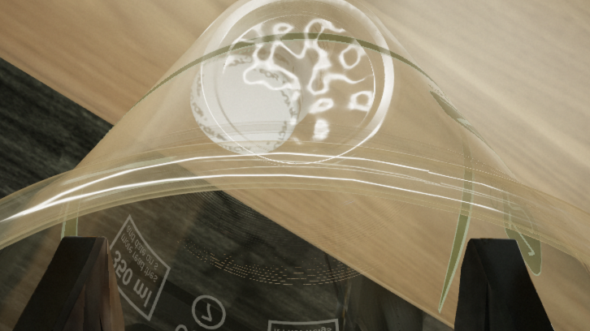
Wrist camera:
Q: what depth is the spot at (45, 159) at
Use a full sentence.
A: The depth of the spot at (45, 159) is 1.742 meters.
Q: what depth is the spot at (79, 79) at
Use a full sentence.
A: The depth of the spot at (79, 79) is 0.336 meters.
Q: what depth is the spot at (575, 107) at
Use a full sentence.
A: The depth of the spot at (575, 107) is 0.296 meters.
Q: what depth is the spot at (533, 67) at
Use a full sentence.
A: The depth of the spot at (533, 67) is 0.290 meters.
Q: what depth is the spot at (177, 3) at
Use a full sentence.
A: The depth of the spot at (177, 3) is 0.305 meters.
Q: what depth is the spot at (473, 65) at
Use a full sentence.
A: The depth of the spot at (473, 65) is 0.294 meters.
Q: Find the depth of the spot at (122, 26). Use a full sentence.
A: From where the picture was taken, the spot at (122, 26) is about 0.316 meters away.
